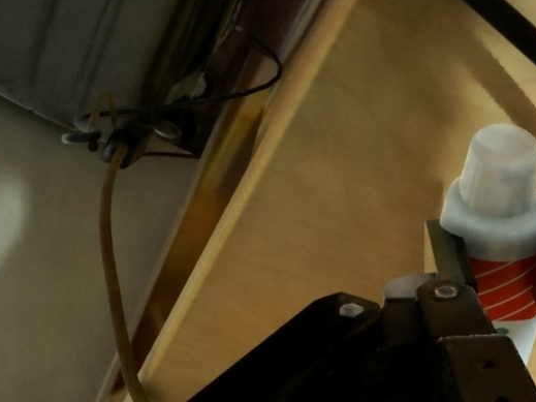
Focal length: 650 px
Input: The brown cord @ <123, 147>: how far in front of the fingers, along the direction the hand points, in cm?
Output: 22.0 cm
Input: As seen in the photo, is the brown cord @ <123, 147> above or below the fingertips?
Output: above
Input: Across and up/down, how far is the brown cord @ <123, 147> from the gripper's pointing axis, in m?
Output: left: 0.177 m, down: 0.034 m
